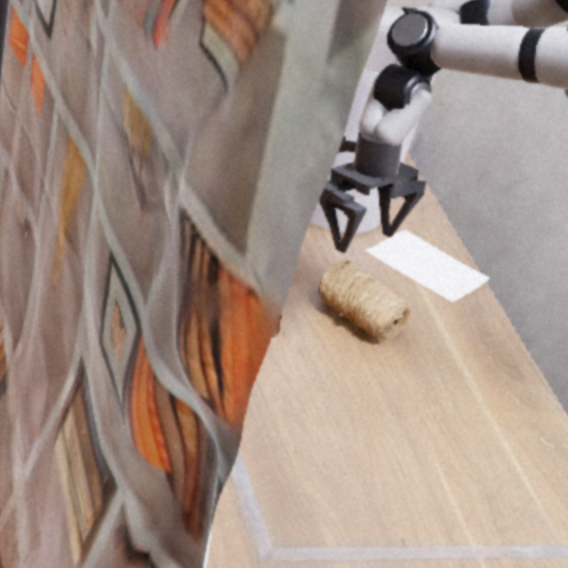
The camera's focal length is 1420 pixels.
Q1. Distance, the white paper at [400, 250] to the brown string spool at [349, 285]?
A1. 0.23m

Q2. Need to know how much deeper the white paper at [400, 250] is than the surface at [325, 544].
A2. 0.56m

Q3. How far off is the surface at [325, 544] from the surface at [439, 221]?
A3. 0.79m

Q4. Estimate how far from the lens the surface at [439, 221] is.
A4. 2.17m

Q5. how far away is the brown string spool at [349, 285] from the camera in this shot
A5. 1.85m

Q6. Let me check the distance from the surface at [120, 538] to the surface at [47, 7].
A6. 0.53m

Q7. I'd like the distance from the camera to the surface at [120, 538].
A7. 1.15m

